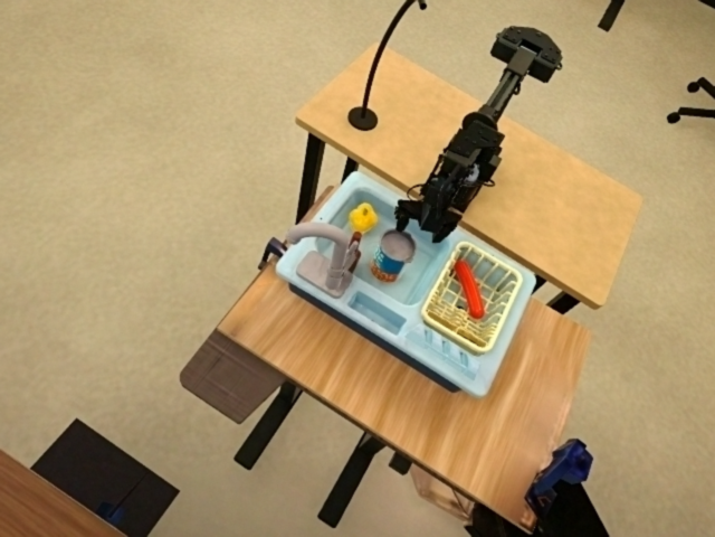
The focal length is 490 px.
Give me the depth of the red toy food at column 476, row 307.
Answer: Around 85.6 cm.
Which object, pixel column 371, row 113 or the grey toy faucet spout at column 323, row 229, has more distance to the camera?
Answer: Pixel column 371, row 113.
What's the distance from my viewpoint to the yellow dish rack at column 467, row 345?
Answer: Around 78.8 cm.
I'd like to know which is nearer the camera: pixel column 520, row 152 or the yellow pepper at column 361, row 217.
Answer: The yellow pepper at column 361, row 217.
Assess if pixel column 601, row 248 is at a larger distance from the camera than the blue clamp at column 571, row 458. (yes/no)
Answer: Yes.
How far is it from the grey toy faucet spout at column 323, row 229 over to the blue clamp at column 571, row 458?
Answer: Around 51.1 cm.
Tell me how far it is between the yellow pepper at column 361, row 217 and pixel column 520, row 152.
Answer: Around 55.3 cm.
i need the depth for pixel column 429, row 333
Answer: Around 78.0 cm.
